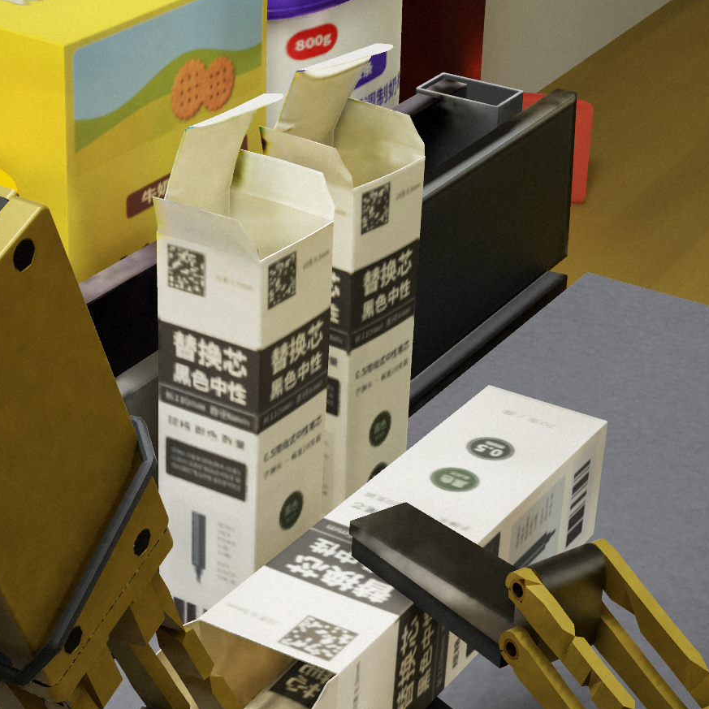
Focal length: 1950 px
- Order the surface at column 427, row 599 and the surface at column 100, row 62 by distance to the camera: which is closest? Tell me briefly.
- The nearer one is the surface at column 427, row 599.
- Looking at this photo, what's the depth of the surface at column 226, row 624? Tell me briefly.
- The camera is 0.537 m from the surface at column 226, row 624.
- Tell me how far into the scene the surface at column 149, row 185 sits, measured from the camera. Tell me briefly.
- The camera is 0.890 m from the surface at column 149, row 185.
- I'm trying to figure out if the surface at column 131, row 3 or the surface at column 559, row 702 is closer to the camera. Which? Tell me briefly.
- Closer: the surface at column 559, row 702
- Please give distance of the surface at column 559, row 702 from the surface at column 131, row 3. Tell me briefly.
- Around 0.463 m, point to point.
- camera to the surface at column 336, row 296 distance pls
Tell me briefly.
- It's roughly 0.753 m from the lens.
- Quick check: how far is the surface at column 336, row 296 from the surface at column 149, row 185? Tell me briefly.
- It's about 0.172 m.
